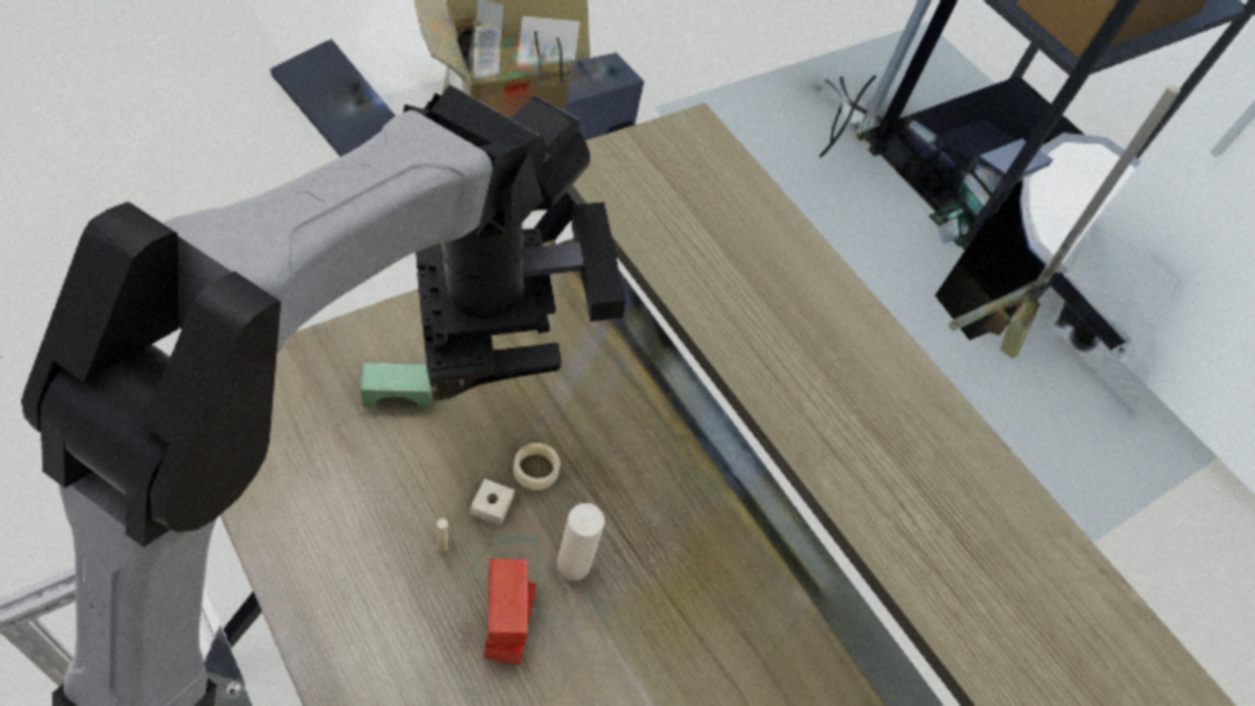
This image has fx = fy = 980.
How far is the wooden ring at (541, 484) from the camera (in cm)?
87.6
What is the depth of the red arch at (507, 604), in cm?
74.1
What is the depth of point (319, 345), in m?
0.92
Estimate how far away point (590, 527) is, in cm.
75.7
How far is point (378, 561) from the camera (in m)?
0.81
